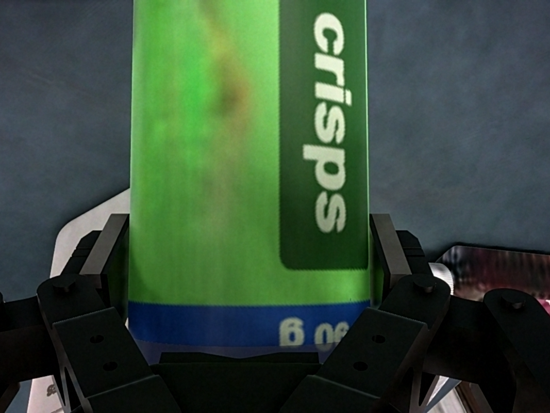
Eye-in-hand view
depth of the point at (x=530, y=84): 44.2 cm
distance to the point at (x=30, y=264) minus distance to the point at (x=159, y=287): 29.4 cm
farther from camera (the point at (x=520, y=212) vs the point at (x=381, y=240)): the point at (x=520, y=212)
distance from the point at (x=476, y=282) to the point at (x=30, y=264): 31.9 cm
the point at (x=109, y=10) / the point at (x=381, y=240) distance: 25.0 cm
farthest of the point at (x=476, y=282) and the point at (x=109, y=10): the point at (x=476, y=282)
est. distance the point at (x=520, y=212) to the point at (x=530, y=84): 11.6 cm
